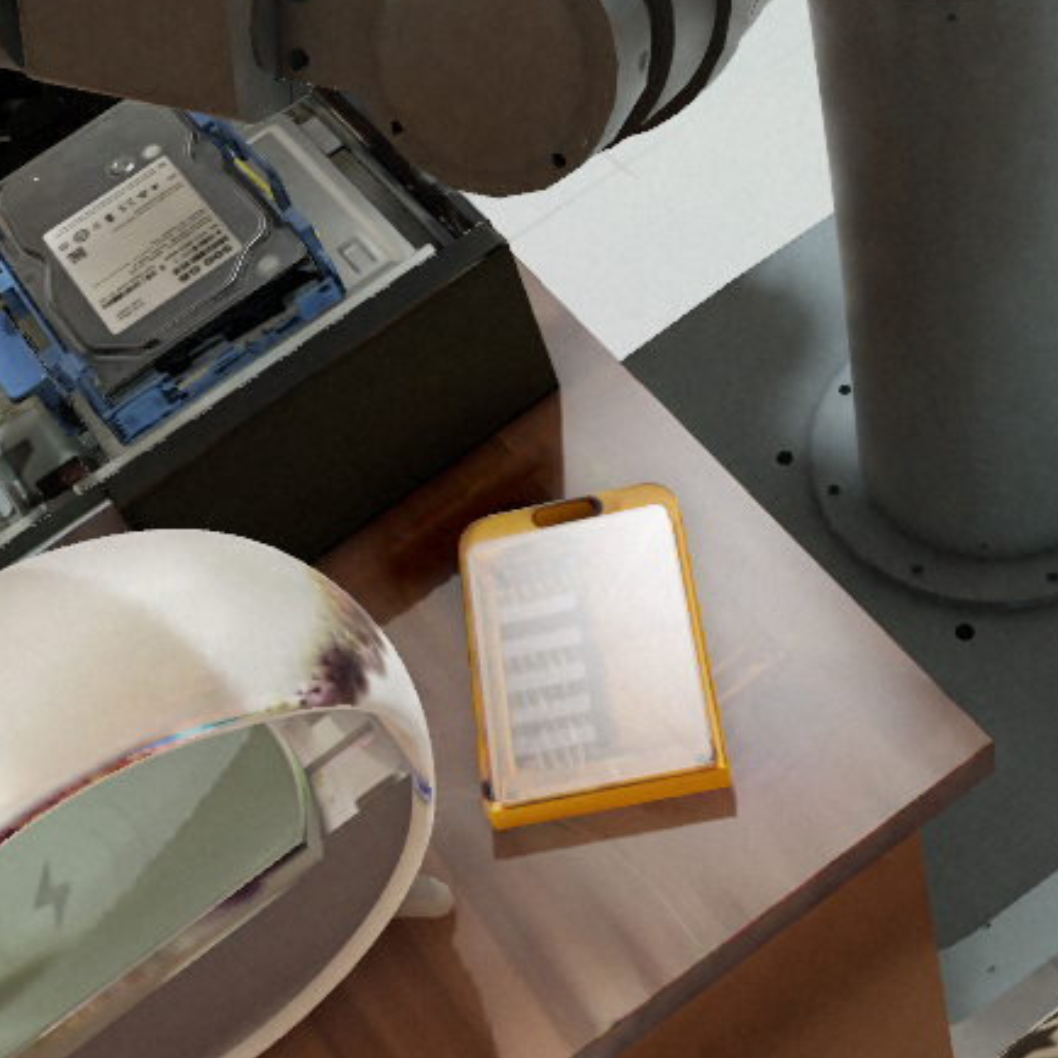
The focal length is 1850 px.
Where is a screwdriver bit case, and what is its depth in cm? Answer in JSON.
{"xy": [591, 659], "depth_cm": 72.1}
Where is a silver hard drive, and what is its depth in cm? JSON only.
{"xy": [149, 286], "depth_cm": 75.8}
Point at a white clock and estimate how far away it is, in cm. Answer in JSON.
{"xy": [174, 810], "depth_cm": 61.3}
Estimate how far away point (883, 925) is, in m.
0.78
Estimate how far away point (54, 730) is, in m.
0.51
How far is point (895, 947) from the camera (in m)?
0.80
